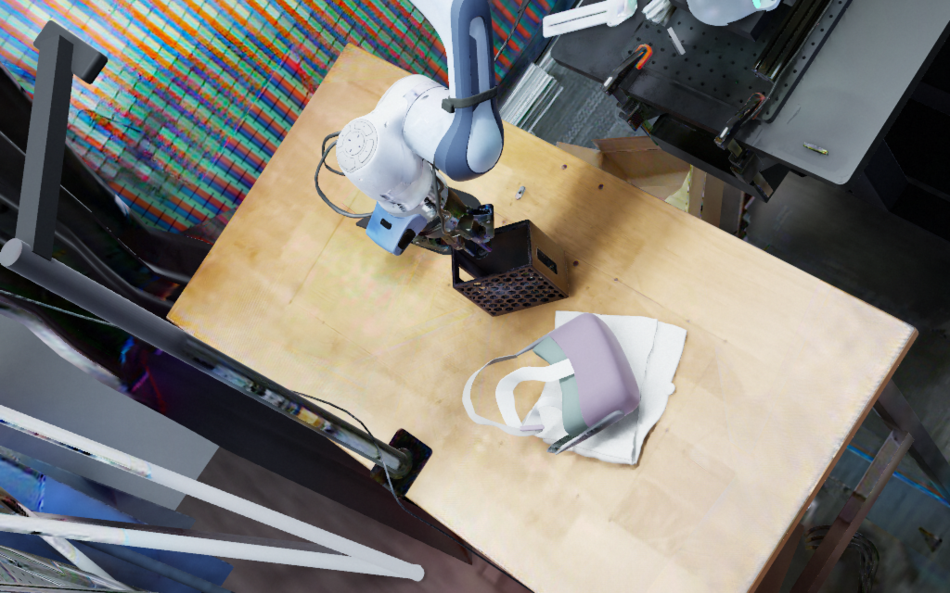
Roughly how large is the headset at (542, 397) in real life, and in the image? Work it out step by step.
Actual size ≈ 22.1 cm
Endpoints: (489, 425), (625, 355)
Size in pixels = sqrt((625 - 489)^2 + (425 - 355)^2) = 153 px
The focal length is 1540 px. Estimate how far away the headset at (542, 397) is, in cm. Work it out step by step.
Distance from the camera = focal length * actual size / size in pixels = 1540 * 22.1 / 153 = 222.4 cm
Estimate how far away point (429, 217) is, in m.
2.107
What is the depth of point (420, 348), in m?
2.475
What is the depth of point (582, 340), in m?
2.222
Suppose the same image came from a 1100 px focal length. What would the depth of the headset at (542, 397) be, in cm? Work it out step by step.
Distance from the camera = focal length * actual size / size in pixels = 1100 * 22.1 / 153 = 158.9 cm
